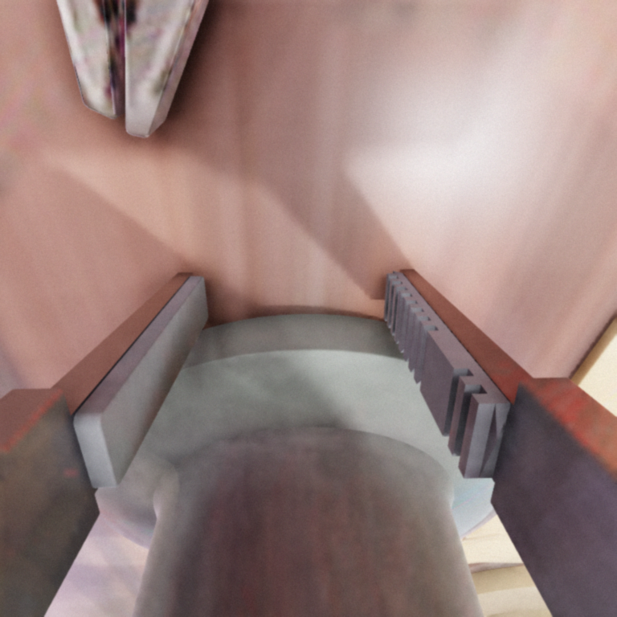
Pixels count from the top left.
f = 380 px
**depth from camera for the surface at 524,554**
~44 mm

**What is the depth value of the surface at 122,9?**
~59 mm

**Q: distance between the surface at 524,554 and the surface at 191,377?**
~77 mm

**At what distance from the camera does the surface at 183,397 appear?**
~101 mm

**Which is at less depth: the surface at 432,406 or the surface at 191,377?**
The surface at 432,406

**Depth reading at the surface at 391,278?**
~93 mm

